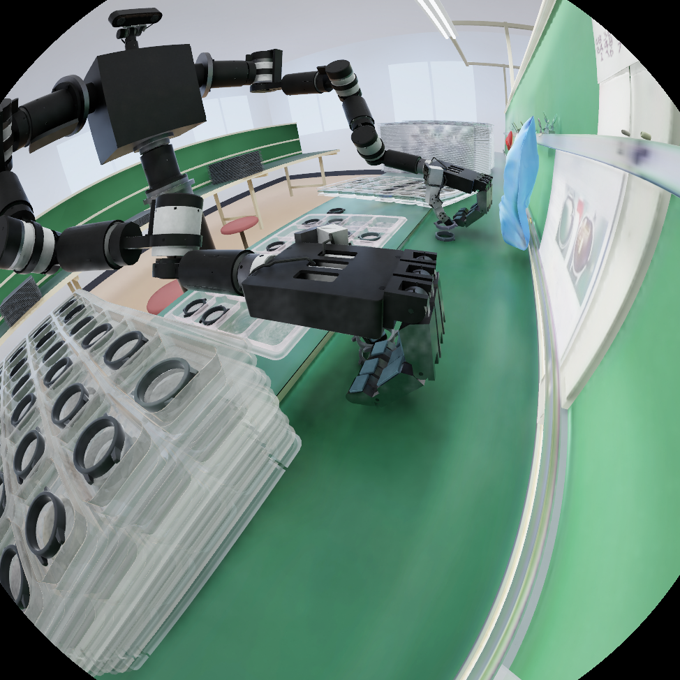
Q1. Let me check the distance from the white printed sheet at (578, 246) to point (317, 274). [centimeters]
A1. 28.7 centimeters

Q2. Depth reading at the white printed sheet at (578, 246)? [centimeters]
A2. 22.5 centimeters

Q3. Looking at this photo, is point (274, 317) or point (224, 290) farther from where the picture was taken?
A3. point (224, 290)

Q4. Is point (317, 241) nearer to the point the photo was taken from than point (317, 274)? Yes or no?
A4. no

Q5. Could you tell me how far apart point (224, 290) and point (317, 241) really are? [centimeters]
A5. 11.6 centimeters

